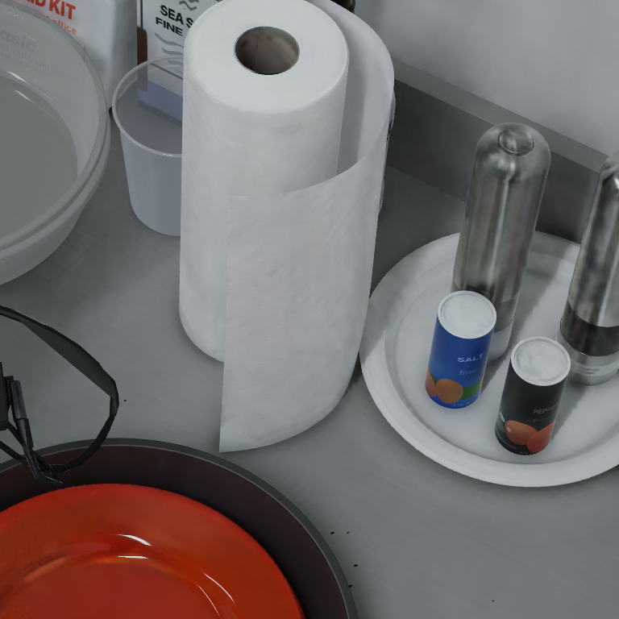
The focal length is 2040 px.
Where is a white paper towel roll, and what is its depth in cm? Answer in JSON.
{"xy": [266, 265], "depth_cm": 127.3}
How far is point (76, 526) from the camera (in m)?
1.360
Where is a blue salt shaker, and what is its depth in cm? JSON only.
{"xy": [459, 309], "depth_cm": 141.5}
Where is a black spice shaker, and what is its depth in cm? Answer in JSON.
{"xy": [532, 411], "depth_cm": 140.4}
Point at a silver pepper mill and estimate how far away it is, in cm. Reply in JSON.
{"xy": [492, 228], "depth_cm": 136.9}
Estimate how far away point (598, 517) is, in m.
1.426
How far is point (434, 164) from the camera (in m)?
1.575
